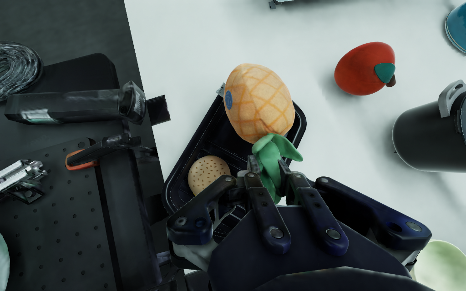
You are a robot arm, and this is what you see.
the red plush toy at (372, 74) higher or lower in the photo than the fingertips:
higher
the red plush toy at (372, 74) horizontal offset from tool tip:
right 6.7 in
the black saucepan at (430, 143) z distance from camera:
8.8 in
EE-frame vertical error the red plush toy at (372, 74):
up 3.7 in
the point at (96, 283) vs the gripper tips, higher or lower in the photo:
lower
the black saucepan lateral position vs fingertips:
right 9.4 in
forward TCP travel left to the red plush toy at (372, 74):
4.2 in
